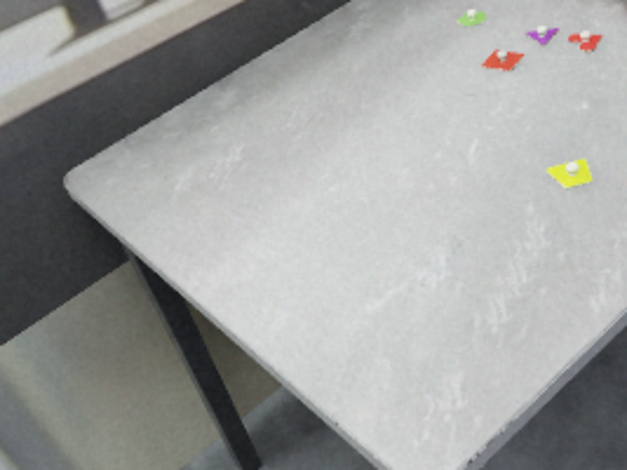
What's the depth of the spot at pixel <41, 450> in this frame? (in centimeters)
125.5
For my depth test, please say which of the spot at pixel <339, 5> and the spot at pixel <236, 391> is the farther object.
spot at pixel <236, 391>
What's the distance from my viewpoint to the spot at pixel <193, 156>? (in centimeters)
101.6
What's the spatial distance between the spot at pixel <236, 78> and the spot at pixel <236, 391>? (in centimeters)
65.0
distance from camera to the spot at pixel <510, 5>? (in centimeters)
112.6
